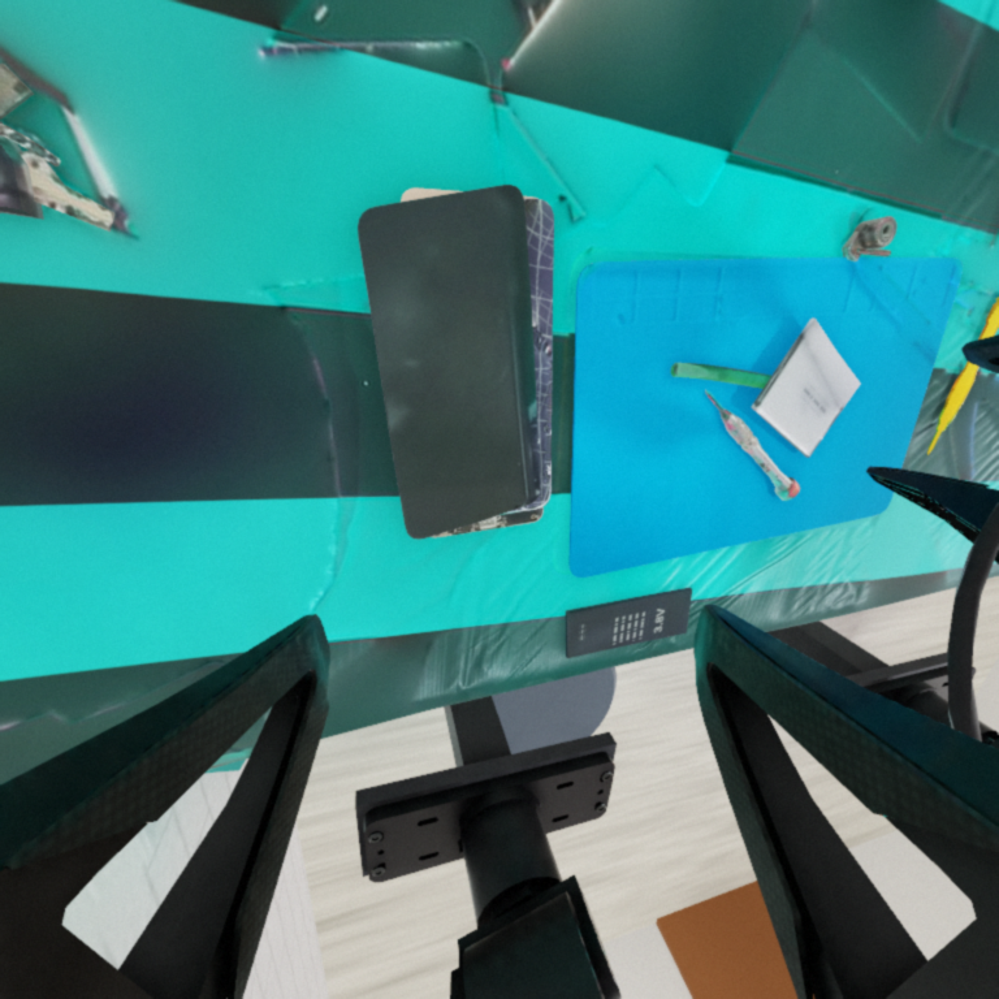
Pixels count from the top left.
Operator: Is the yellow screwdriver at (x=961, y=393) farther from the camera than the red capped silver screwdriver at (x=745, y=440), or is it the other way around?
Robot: Of the pair the yellow screwdriver at (x=961, y=393) and the red capped silver screwdriver at (x=745, y=440), the one farther out is the yellow screwdriver.
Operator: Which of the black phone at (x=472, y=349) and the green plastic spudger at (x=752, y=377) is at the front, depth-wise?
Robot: Between the black phone at (x=472, y=349) and the green plastic spudger at (x=752, y=377), the one more in the foreground is the black phone.
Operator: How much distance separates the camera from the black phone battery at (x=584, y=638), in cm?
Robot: The black phone battery at (x=584, y=638) has a depth from the camera of 31.5 centimeters.
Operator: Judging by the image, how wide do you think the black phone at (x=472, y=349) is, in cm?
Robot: The span of the black phone at (x=472, y=349) from edge to edge is 7.6 centimeters.
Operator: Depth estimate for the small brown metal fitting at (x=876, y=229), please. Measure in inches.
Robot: From the lens, the small brown metal fitting at (x=876, y=229) is about 9.8 inches away.
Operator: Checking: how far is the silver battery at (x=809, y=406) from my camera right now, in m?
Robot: Along the camera's viewing axis, the silver battery at (x=809, y=406) is 0.285 meters out.
